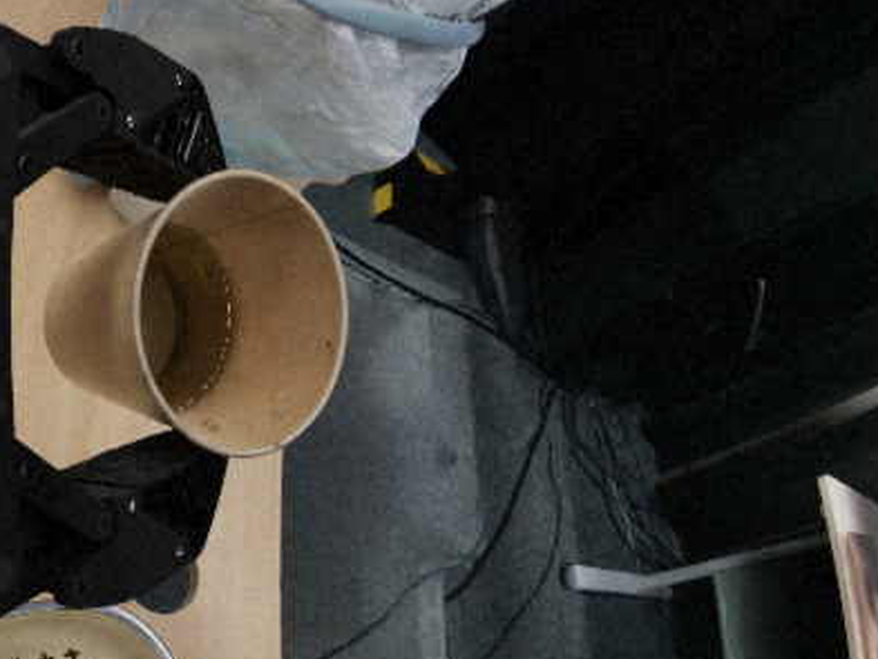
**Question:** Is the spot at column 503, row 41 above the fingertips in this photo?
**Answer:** yes

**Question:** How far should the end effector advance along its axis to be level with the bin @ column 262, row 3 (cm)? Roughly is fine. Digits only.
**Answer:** 8

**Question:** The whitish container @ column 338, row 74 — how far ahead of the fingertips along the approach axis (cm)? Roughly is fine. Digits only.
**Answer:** 13

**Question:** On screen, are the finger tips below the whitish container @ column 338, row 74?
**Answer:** yes

